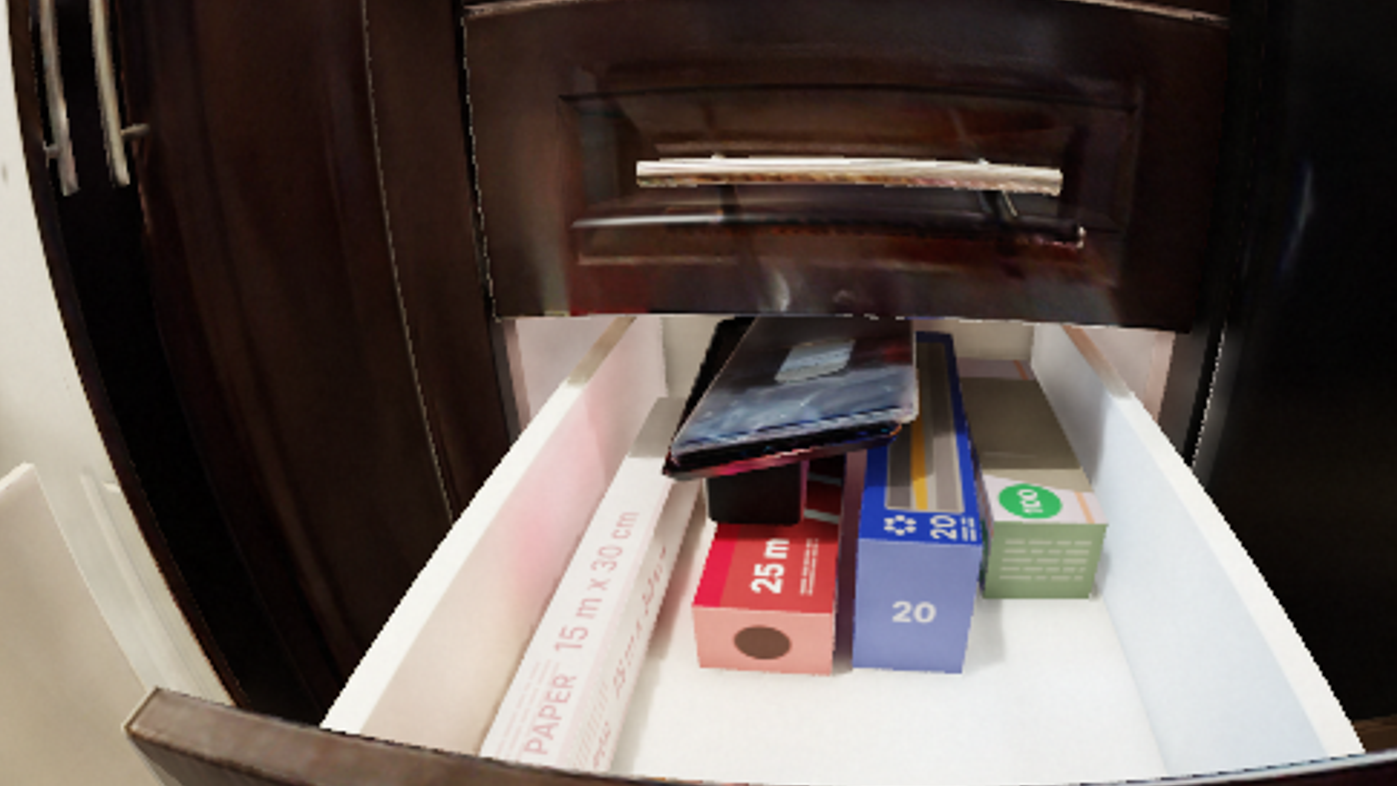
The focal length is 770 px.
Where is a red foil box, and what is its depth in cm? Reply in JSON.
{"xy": [738, 614], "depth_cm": 35.7}
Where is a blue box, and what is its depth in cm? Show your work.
Pixel: (940, 516)
Opposite edges: (861, 498), (975, 504)
Size in pixels = sqrt((975 - 861)^2 + (504 - 498)^2) = 114 px
Physical size: about 5.5 cm
Distance from the camera = focal length * physical size / size in pixels = 770 * 5.5 / 114 = 37.1 cm
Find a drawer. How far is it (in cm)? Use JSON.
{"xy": [833, 154], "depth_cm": 35.7}
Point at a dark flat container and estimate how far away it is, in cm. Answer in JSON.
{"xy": [753, 418], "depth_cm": 38.6}
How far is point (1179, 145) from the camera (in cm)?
33.2
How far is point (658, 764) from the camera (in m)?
0.33
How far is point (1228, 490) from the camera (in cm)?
36.3
